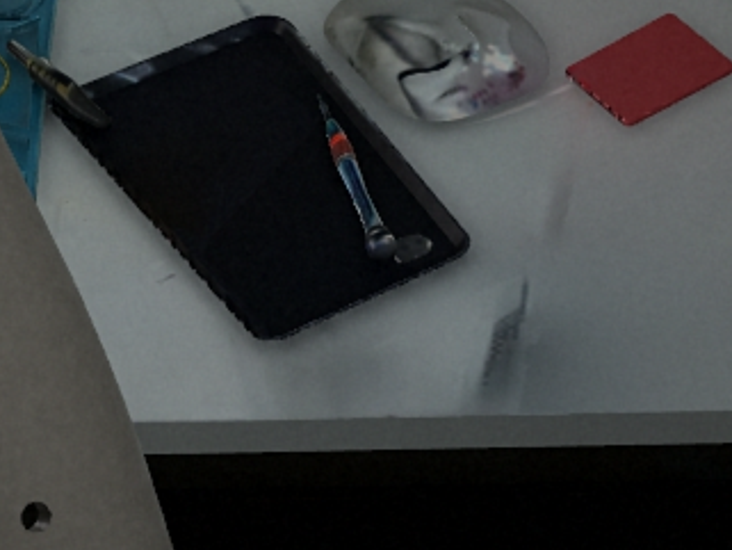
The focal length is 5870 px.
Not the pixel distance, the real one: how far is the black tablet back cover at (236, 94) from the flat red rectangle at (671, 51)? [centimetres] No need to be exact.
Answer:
That's roughly 21 cm.
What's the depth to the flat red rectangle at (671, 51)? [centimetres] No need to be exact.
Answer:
Depth: 276 cm.
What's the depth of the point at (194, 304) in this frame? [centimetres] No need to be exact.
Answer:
Roughly 267 cm from the viewpoint.
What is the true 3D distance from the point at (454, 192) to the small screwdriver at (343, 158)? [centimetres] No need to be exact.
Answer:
I get 5 cm.
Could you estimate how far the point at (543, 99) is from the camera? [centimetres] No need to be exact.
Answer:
Estimated at 275 cm.
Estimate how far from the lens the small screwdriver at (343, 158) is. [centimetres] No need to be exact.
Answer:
Looks like 272 cm.
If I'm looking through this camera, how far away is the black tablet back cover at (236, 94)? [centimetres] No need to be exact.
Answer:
Roughly 278 cm.
